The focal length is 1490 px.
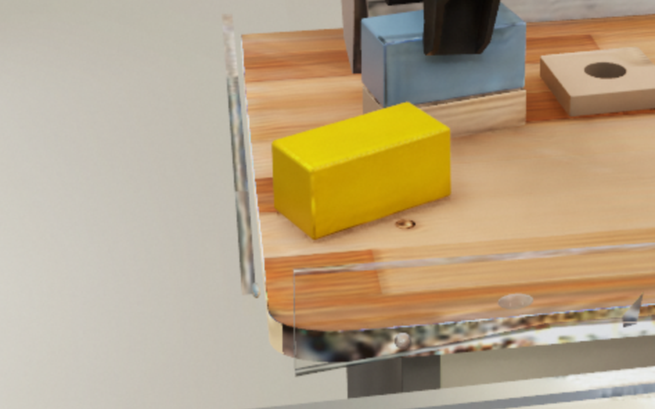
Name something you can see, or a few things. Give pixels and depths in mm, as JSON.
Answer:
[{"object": "plain wooden block", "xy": [514, 106], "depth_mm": 598}, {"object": "yellow block", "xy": [333, 193], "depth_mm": 521}]

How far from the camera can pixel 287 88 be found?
2.115 ft

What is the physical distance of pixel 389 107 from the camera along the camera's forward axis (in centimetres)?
55.5

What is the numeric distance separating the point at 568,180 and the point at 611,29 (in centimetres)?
15.6

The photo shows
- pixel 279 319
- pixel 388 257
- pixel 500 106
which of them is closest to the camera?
pixel 279 319

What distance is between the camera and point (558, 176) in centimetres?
56.4

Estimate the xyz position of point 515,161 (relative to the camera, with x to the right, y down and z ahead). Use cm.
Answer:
(7.3, -1.7, 57.6)

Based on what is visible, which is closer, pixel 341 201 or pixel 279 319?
pixel 279 319

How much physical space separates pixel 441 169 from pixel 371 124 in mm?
30

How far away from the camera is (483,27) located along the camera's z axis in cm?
56.3

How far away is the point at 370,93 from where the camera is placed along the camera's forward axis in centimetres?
59.8

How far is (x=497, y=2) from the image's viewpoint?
0.553 metres

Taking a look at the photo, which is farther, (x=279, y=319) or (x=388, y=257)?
(x=388, y=257)

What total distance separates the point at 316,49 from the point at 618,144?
0.161 meters

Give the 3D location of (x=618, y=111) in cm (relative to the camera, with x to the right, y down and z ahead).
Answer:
(11.9, -3.8, 61.0)

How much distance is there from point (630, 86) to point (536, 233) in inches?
4.48

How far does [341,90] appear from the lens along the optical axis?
2.101ft

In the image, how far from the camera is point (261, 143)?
0.598 meters
